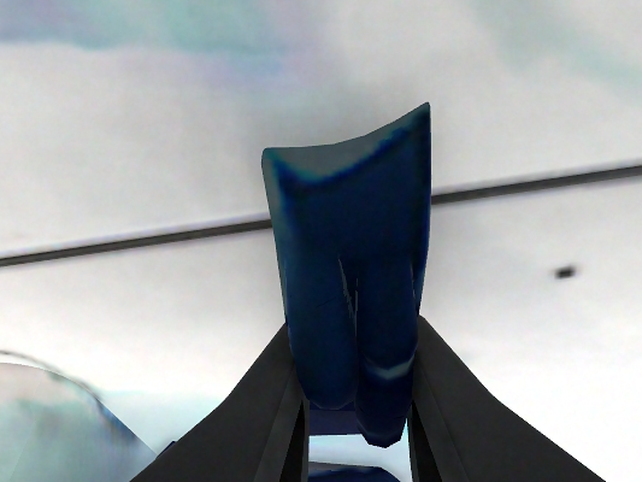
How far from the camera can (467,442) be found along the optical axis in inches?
2.65

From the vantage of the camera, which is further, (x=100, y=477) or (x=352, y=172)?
(x=100, y=477)

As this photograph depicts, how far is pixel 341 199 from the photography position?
86 millimetres

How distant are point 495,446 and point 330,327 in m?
0.029

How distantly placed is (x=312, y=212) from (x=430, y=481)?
0.046m

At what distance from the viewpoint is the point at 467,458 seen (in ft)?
0.211

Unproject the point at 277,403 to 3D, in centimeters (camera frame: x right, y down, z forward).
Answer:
(-0.5, 2.0, 7.9)

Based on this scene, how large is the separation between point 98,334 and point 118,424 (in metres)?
0.045

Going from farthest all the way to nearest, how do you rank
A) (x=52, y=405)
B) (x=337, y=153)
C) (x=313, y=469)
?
(x=313, y=469) > (x=52, y=405) > (x=337, y=153)

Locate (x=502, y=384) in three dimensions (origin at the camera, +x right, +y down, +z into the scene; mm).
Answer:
(49, 38, 167)

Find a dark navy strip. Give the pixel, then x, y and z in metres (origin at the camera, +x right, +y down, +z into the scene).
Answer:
[357, 356], at (0.005, 0.017, 0.095)

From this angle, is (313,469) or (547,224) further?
(313,469)

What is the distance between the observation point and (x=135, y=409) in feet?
0.586

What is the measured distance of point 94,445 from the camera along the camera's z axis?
170 millimetres

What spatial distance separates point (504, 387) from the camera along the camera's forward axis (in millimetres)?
168

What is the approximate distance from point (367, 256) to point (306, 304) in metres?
0.012

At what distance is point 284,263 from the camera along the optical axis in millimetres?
92

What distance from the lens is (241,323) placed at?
146mm
